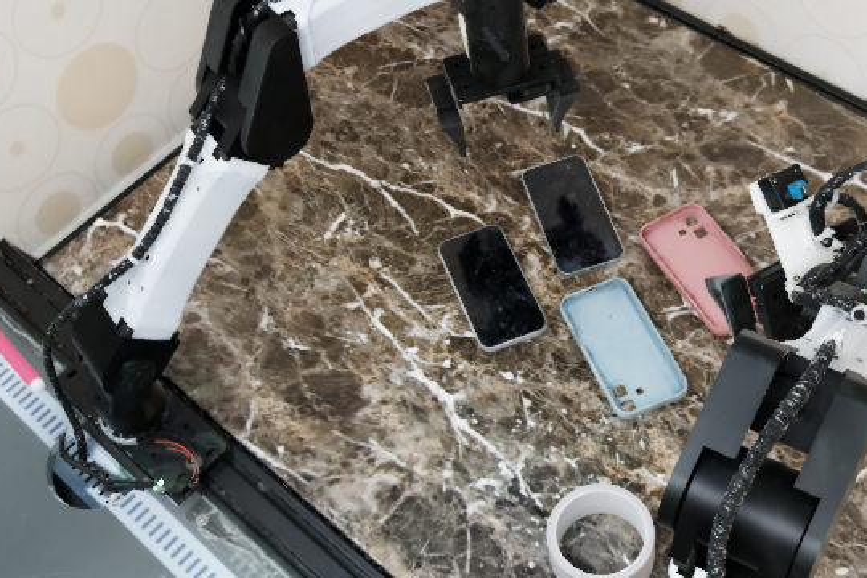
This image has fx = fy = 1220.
**The black phone at pixel 477,264: how wide?**
0.2 feet

**I want to know how far the light blue phone case at pixel 609,341 is from the camera.**
3.9 feet

**How far is the black phone at pixel 477,264 from the light blue phone case at pixel 609,341?**
0.5 feet

